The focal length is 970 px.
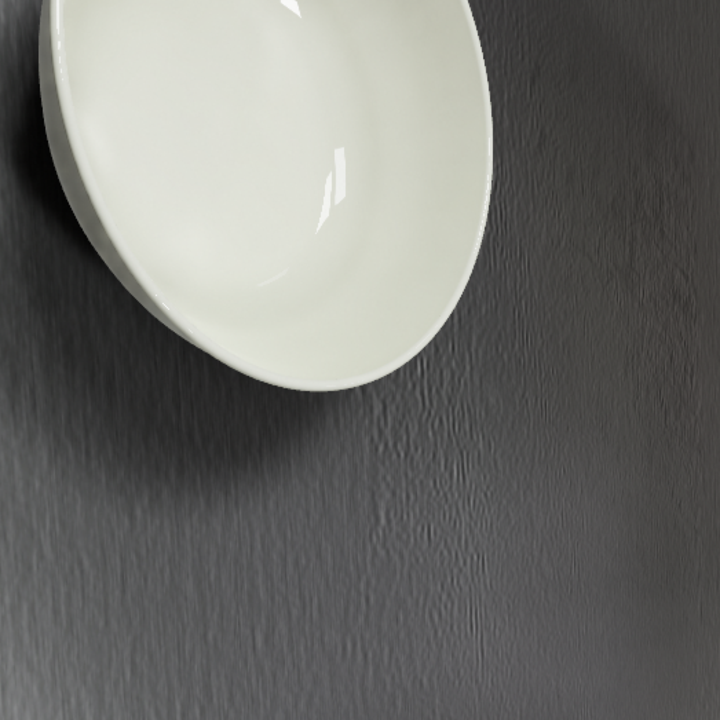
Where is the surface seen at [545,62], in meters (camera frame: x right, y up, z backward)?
(0.071, 0.115, -0.400)

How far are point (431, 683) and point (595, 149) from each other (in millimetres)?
231

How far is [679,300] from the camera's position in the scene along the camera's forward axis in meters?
0.475

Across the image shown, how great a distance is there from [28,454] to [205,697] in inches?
3.46

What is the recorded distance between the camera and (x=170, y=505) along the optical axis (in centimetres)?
25.7

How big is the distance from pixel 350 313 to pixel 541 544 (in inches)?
6.40

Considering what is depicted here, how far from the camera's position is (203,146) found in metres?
0.262

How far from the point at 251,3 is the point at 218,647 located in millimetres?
179

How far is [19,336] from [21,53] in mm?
68

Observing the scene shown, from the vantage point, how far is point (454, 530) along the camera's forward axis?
34.6 centimetres

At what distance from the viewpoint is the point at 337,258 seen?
0.927 feet

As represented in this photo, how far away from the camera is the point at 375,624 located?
314 millimetres

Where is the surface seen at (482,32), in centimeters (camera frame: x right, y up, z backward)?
(4.3, 11.8, -37.1)

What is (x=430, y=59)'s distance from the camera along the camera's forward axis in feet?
0.929

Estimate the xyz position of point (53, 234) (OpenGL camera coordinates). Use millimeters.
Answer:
(-76, 31, -237)

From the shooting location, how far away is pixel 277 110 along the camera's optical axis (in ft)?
0.919

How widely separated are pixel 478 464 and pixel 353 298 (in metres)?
0.111

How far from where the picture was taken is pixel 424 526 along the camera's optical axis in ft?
1.097
